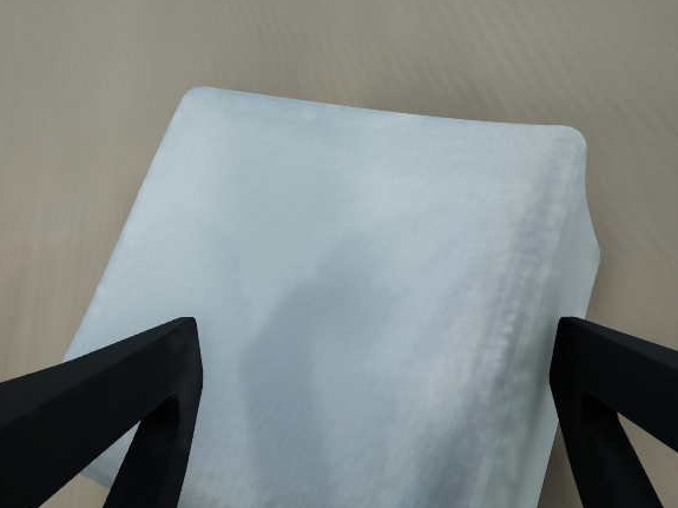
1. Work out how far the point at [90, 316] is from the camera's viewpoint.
5.4 in
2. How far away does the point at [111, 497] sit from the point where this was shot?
3.4 in
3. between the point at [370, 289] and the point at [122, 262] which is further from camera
The point at [122, 262]
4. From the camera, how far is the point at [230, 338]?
4.7 in
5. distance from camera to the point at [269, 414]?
4.3 in
